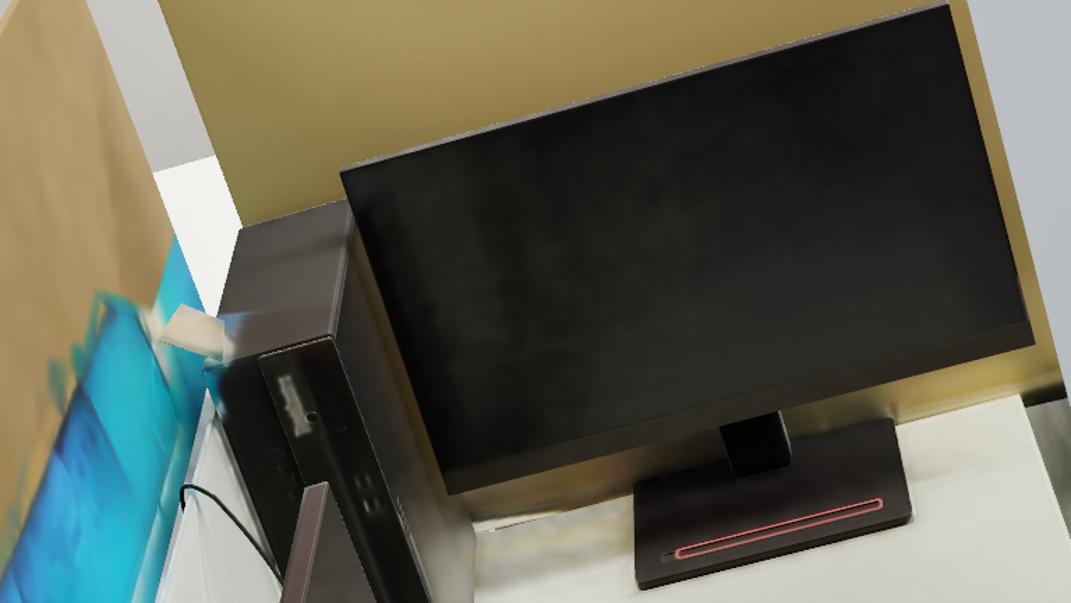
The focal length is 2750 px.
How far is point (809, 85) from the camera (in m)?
2.103
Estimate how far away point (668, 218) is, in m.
2.146
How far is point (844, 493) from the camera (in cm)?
225.7
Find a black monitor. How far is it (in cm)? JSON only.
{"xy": [762, 272], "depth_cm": 215.8}
